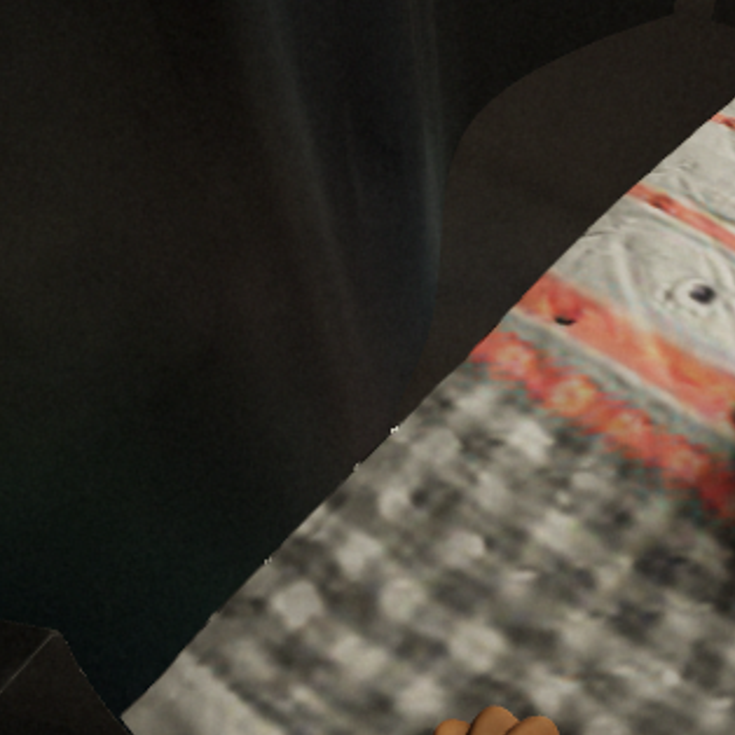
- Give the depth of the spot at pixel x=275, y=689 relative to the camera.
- 17 centimetres.
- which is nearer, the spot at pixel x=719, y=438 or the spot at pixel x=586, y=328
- That would be the spot at pixel x=719, y=438.
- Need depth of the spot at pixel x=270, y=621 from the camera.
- I'd say 18 centimetres.
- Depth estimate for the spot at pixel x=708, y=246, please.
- Maybe 22 centimetres.
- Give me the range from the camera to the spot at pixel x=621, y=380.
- I'd say 20 centimetres.
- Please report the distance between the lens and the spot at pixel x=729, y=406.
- Roughly 19 centimetres.
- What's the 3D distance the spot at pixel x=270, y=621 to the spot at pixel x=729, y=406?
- Somewhere around 15 centimetres.
